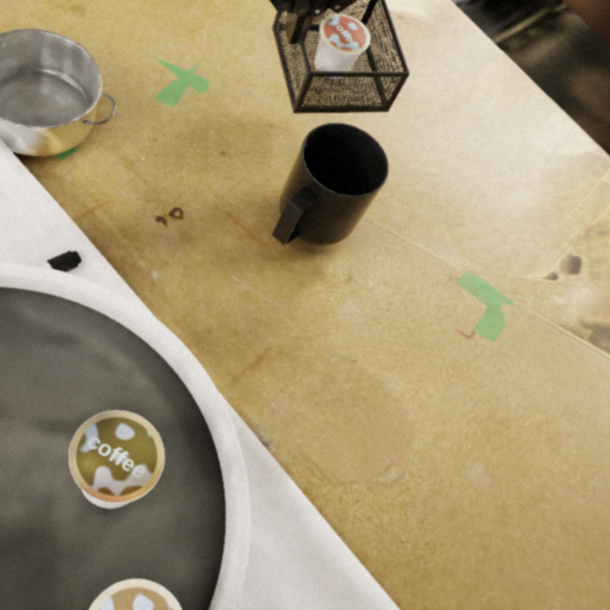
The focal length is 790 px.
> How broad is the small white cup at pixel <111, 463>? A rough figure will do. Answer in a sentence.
In reality, the small white cup at pixel <111, 463> is 0.05 m wide.
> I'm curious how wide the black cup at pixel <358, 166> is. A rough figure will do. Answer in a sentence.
The physical width of the black cup at pixel <358, 166> comes out to 0.08 m.
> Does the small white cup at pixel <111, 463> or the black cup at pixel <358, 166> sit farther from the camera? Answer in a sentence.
Comparing the black cup at pixel <358, 166> and the small white cup at pixel <111, 463>, the more distant object is the black cup.
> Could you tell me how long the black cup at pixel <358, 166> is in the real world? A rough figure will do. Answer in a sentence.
In the real world, the longest dimension of the black cup at pixel <358, 166> is about 0.12 m.
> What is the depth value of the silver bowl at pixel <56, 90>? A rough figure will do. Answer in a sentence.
The silver bowl at pixel <56, 90> sits 0.80 m from the camera.
